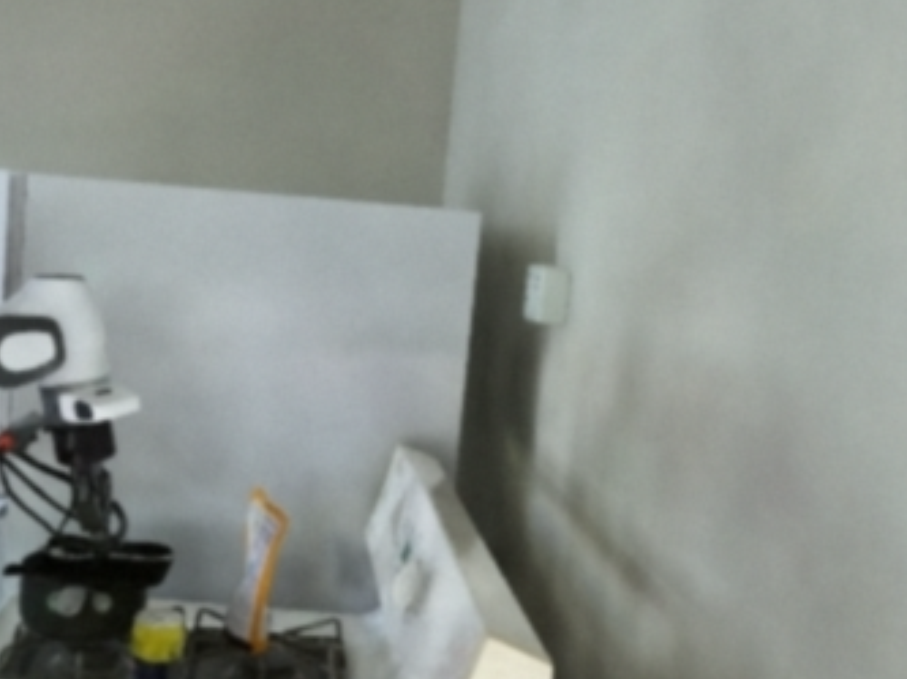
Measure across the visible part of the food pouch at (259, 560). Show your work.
Physical size ~ 18.6 cm
Opposite edges: (242, 648), (271, 504)
Size in the image = sqrt((271 - 242)**2 + (648 - 504)**2) = 147 px
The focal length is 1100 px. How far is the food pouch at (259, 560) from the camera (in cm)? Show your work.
Depth = focal length * physical size / size in the image = 1100 * 18.6 / 147 = 139.2 cm
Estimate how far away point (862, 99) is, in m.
0.781
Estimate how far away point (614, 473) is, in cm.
126.8
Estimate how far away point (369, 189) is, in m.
2.792
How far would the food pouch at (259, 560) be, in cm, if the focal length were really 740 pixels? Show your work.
Depth = focal length * physical size / size in the image = 740 * 18.6 / 147 = 93.6 cm
